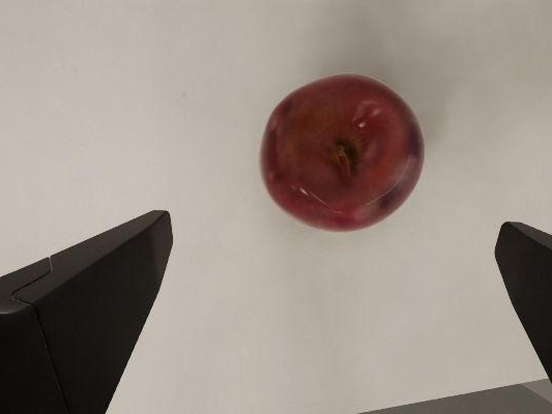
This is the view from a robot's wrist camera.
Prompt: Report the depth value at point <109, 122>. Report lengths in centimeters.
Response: 26.9 cm

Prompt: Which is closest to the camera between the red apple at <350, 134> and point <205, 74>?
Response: the red apple at <350, 134>

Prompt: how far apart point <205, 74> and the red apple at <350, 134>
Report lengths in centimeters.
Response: 12.4 cm

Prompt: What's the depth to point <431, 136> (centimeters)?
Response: 25.6 cm

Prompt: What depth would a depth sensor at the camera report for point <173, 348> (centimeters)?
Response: 25.2 cm

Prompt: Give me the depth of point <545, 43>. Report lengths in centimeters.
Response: 25.8 cm

